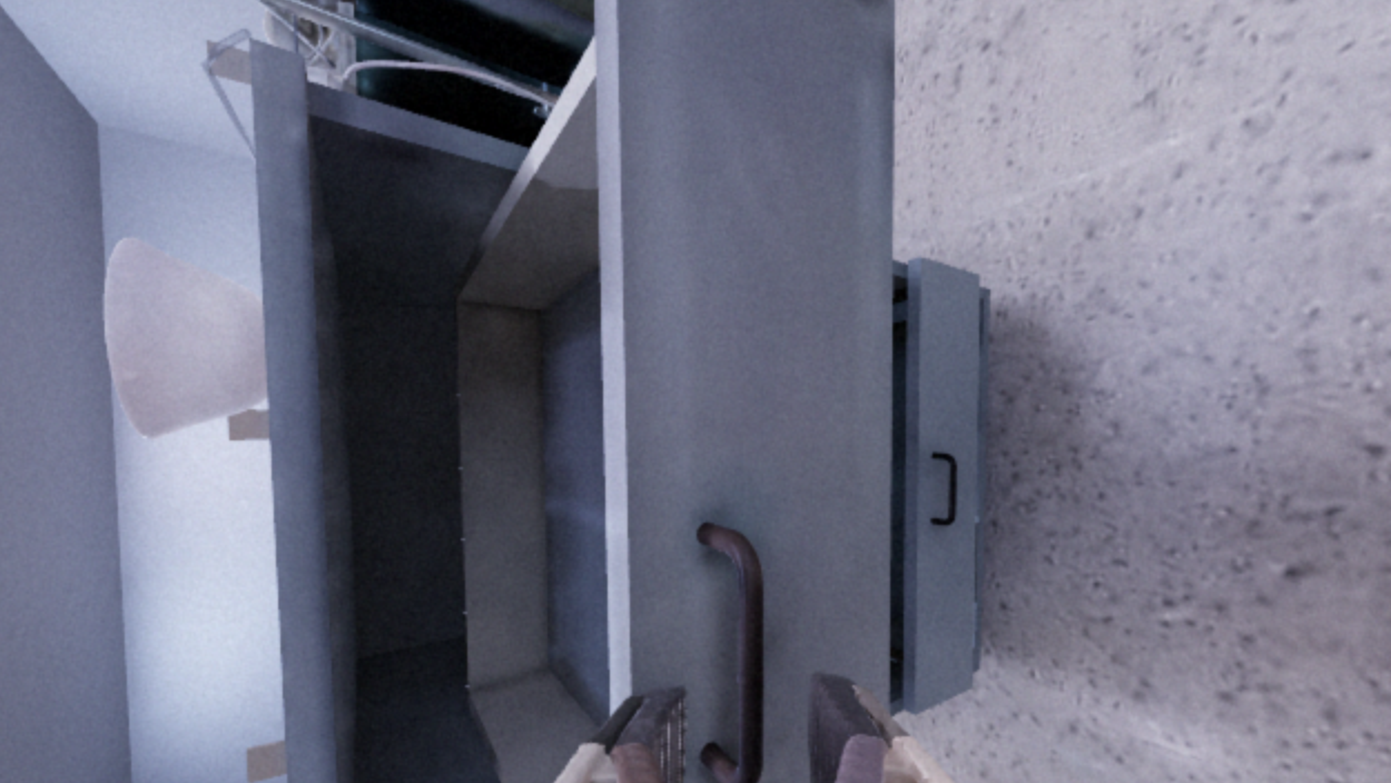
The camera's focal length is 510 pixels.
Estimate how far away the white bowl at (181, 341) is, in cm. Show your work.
Actual size: about 10.4 cm
Edges: (181, 260), (189, 426)
Size in pixels = sqrt((189 - 181)^2 + (426 - 260)^2) = 166 px
Depth = focal length * actual size / size in pixels = 510 * 10.4 / 166 = 32.0 cm
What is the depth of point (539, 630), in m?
0.69
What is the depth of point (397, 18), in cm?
90.4
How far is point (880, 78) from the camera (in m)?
0.23
